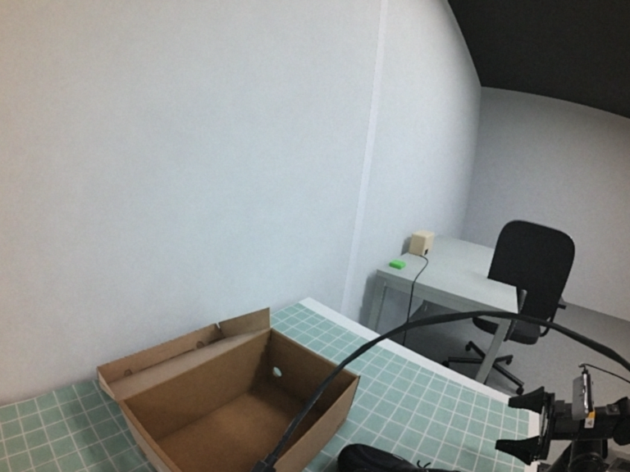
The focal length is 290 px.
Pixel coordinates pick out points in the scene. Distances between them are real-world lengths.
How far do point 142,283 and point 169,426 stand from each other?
0.295m

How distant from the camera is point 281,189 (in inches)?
31.54

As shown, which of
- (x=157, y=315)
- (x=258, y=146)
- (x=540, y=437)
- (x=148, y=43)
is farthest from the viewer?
(x=258, y=146)

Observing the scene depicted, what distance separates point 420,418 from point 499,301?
879mm

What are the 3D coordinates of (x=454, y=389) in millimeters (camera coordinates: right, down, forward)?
(334, 367, 573)

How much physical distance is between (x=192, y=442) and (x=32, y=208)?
476 millimetres

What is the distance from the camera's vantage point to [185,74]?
19.13 inches

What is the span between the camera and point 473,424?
17.97 inches

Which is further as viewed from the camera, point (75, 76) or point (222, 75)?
point (222, 75)

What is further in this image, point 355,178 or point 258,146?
point 355,178

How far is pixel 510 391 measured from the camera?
1455mm

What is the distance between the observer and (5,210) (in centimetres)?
27.7

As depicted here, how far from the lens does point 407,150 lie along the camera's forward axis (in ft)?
4.817

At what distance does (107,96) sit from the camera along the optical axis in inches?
14.89

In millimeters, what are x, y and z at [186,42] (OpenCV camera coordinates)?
(-260, -393, 459)

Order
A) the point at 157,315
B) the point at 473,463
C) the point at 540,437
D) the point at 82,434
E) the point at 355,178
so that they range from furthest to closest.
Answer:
the point at 355,178 → the point at 157,315 → the point at 473,463 → the point at 82,434 → the point at 540,437

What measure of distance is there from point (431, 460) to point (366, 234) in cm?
100.1

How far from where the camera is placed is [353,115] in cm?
98.8

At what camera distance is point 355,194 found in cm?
113.3

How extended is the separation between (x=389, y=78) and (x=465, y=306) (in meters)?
1.069

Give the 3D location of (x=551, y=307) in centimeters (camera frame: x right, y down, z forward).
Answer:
(128.7, 39.0, 118.3)

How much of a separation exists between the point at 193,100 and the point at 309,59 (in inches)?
15.80

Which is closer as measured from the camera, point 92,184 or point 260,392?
point 92,184
